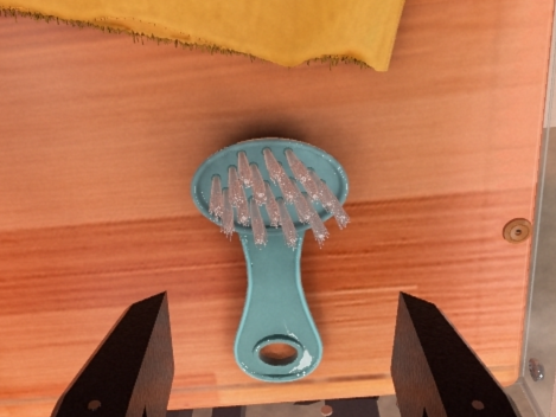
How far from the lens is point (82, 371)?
108 millimetres

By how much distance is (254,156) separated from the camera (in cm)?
15.1

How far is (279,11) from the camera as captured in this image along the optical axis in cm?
13.9

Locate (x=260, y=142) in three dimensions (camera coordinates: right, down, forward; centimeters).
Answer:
(-0.5, -1.7, 14.6)

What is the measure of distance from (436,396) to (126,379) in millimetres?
58

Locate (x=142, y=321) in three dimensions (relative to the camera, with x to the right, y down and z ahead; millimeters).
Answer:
(-29, 24, 122)

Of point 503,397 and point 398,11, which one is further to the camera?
point 398,11

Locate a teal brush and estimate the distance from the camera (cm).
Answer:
(275, 190), 15.6 cm

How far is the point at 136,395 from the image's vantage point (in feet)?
0.347

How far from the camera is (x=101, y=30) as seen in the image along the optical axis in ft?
0.487

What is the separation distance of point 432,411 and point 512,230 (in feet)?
0.282

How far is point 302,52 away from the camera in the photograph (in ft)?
0.463

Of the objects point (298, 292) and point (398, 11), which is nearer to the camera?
point (398, 11)

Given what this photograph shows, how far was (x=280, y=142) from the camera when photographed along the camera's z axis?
146 millimetres

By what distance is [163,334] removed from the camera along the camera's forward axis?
0.427 ft

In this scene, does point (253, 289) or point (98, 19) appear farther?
point (253, 289)

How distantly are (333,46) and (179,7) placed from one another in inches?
1.58

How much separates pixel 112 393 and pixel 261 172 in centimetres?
7.2
